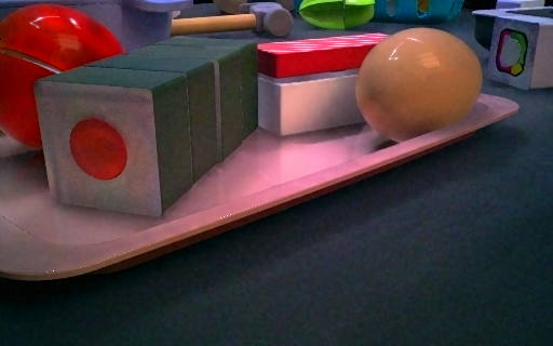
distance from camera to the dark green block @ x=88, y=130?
6.1 inches
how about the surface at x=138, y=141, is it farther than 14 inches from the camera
nope
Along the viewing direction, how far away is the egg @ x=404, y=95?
7.7 inches
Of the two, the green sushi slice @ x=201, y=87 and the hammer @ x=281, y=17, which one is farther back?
the hammer
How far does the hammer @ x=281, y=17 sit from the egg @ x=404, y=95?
12.9 inches
